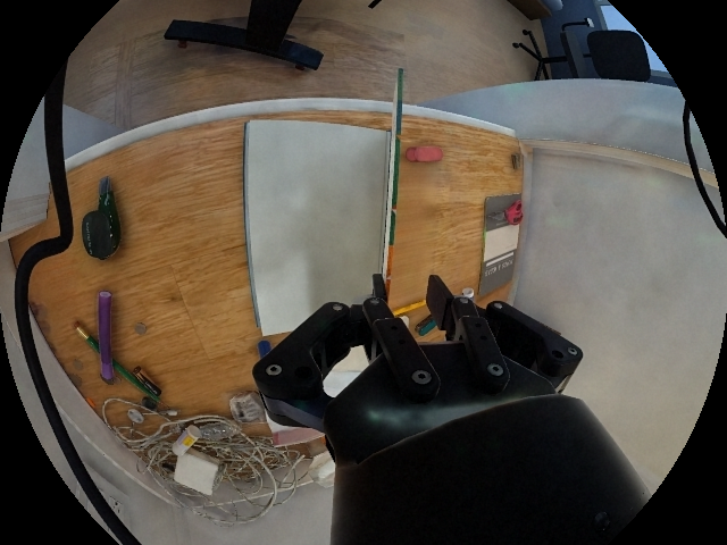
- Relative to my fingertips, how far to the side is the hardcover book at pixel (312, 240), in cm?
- About 7.8 centimeters left.
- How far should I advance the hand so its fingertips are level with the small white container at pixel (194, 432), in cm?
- Roughly 0.6 centimeters ahead of the tips.
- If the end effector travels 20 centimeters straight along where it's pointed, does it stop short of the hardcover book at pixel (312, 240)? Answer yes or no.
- No
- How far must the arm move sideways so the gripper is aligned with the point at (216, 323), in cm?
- 20.1 centimeters left.
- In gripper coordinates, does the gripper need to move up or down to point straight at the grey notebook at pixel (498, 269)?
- It's down in the gripper's frame.
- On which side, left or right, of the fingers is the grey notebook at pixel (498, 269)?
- I'd say right.
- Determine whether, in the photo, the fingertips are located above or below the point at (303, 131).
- The fingertips appear below the point at (303, 131) in the photo.
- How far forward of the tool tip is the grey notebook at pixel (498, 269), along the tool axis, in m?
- Around 0.290 meters to go.
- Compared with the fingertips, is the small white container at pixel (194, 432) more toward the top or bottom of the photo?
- The small white container at pixel (194, 432) is nearer the bottom of the photo than the fingertips.
